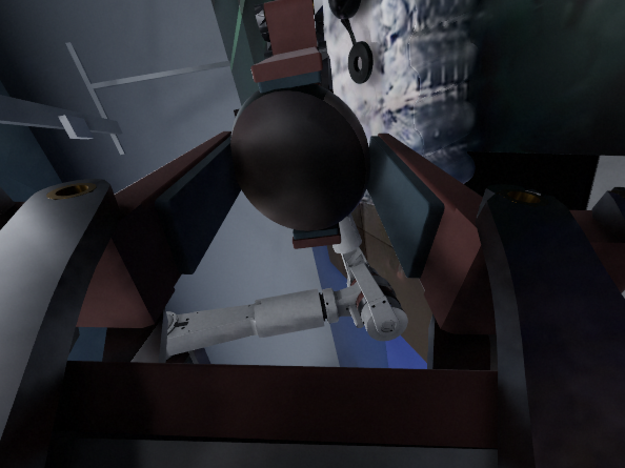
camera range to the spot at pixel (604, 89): 26 centimeters
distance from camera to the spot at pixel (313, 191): 9 centimeters
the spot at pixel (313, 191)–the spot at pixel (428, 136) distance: 35 centimeters
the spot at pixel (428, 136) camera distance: 37 centimeters
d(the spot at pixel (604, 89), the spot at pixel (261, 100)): 37 centimeters
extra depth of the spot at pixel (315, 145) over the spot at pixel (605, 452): 7 centimeters
